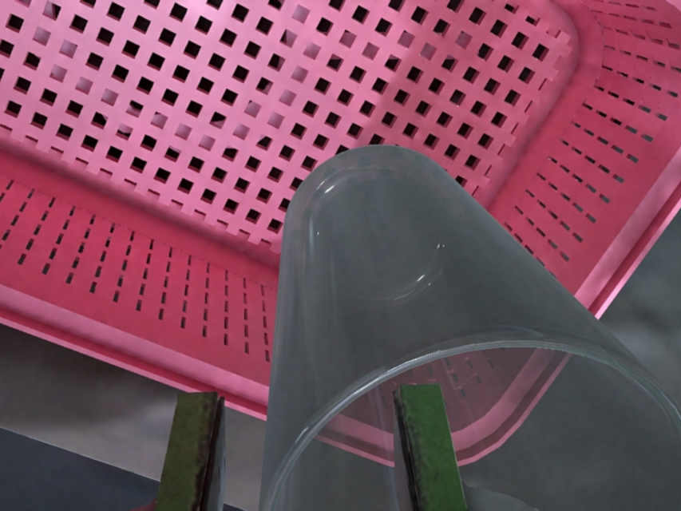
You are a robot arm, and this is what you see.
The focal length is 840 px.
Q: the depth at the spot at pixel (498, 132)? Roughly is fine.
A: 24 cm
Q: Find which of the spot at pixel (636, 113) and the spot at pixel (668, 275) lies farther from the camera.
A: the spot at pixel (668, 275)
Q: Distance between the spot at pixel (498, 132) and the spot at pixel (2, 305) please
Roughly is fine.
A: 14 cm
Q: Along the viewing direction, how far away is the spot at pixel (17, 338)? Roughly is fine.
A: 25 cm
